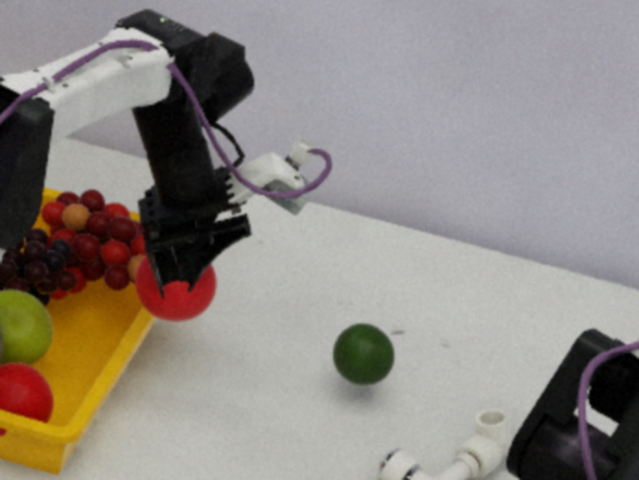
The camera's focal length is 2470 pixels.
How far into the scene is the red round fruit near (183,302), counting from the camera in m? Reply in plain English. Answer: It's about 2.32 m away.
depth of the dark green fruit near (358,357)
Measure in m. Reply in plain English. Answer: I'd estimate 2.41 m.
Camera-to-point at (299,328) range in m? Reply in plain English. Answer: Estimated at 2.56 m.
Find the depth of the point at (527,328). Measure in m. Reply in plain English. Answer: Maybe 2.61 m.
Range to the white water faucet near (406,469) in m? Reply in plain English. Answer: I'd say 2.34 m.
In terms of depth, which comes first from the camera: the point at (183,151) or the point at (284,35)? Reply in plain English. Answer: Closer: the point at (183,151)
